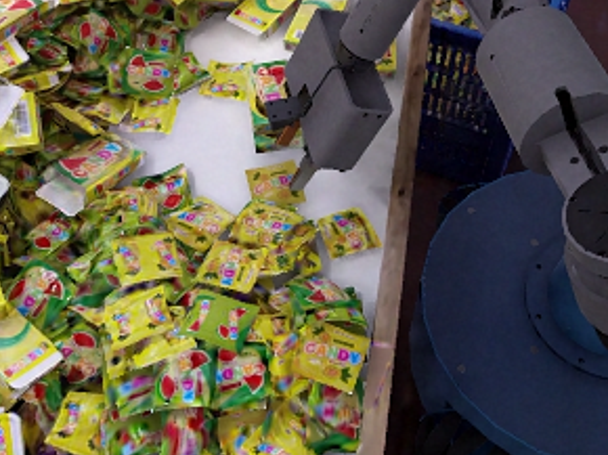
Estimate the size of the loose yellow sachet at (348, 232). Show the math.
Real span ≈ 5.2 cm
Endpoints: (325, 241), (371, 225)
Span in the image = √((371 − 325)² + (241 − 225)²) = 49 px
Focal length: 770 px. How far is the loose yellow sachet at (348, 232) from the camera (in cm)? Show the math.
Depth = focal length × real span ÷ span in the image = 770 × 5.2 ÷ 49 = 81.7 cm
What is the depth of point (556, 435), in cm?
108.9
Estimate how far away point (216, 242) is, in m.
0.81
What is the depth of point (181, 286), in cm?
76.3
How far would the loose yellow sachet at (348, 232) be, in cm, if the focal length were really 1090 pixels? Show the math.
Depth = focal length × real span ÷ span in the image = 1090 × 5.2 ÷ 49 = 115.7 cm
